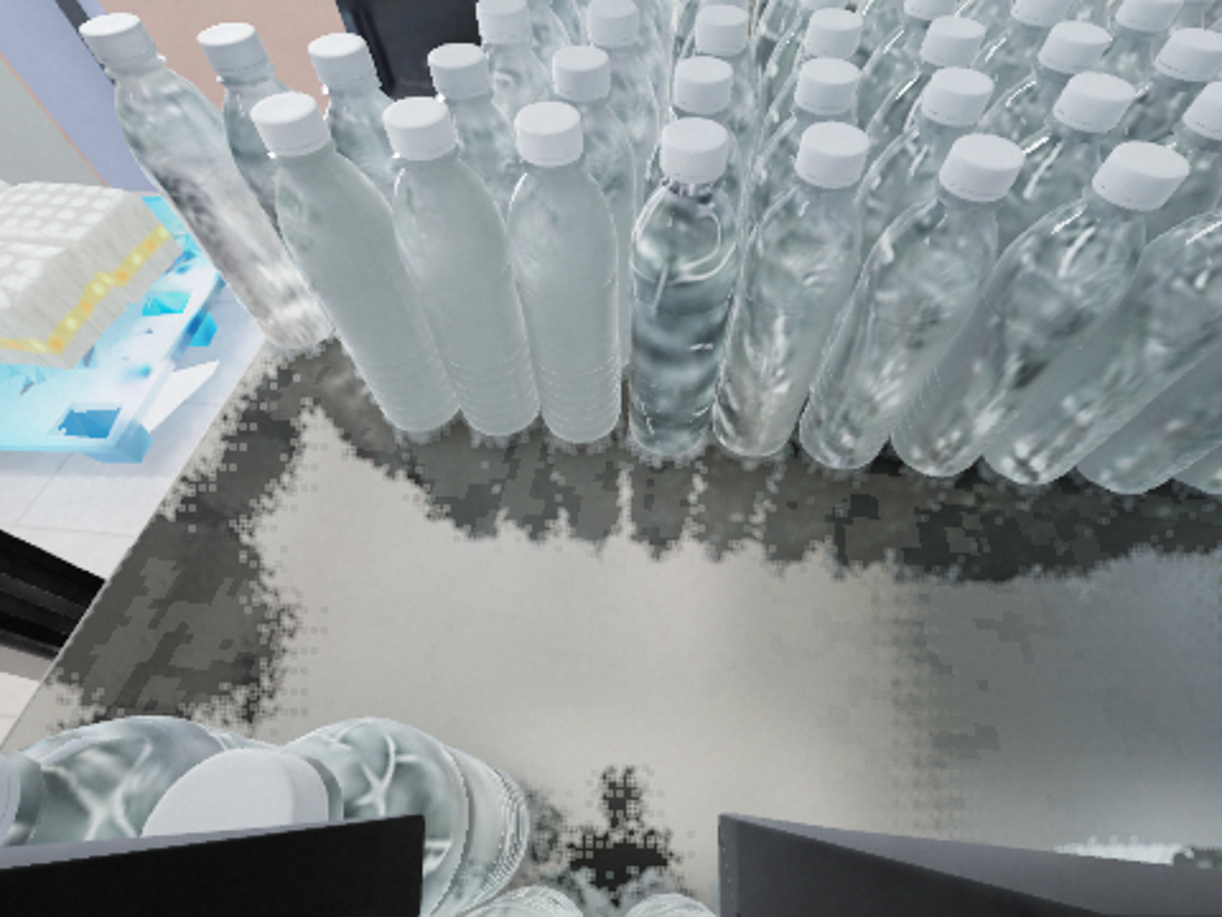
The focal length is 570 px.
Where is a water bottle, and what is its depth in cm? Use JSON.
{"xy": [810, 243], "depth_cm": 26.0}
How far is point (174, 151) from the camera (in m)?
0.323
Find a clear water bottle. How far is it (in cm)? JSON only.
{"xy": [681, 222], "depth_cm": 25.7}
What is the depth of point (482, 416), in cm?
38.6
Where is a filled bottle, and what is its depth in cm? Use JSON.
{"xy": [1101, 266], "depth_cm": 25.2}
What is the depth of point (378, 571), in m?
0.356
